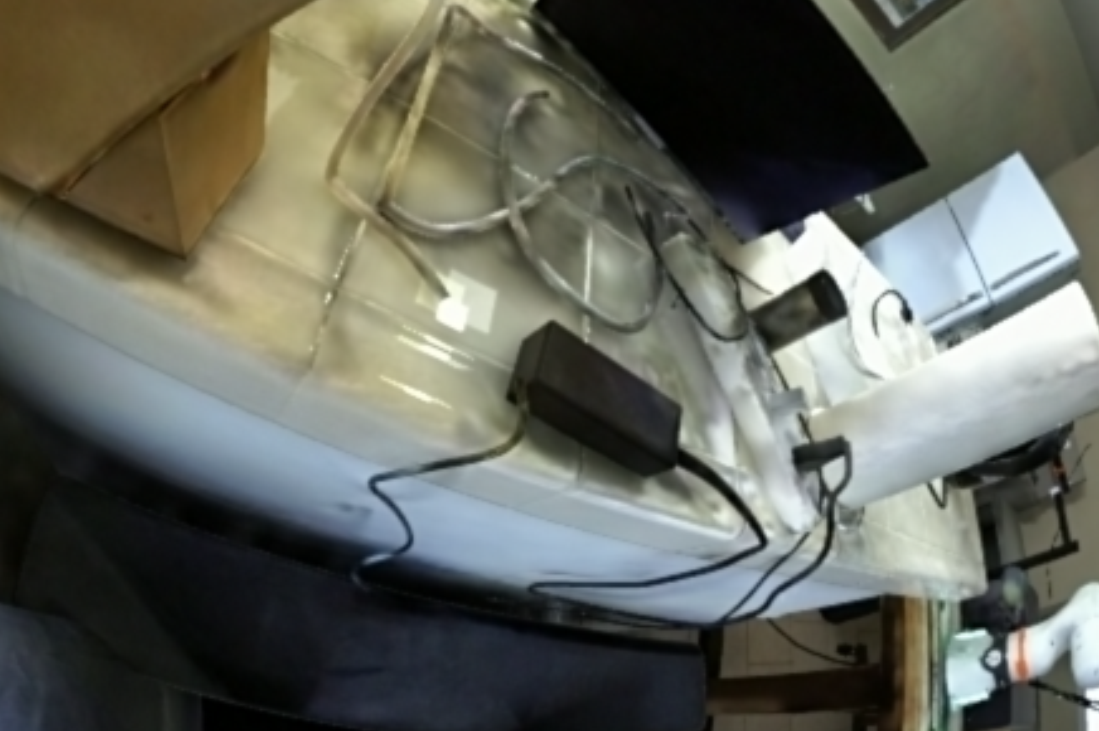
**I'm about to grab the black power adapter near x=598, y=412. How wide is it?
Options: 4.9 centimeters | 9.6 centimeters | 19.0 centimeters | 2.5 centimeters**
4.9 centimeters

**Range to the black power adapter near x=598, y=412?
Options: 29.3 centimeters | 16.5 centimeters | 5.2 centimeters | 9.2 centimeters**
29.3 centimeters

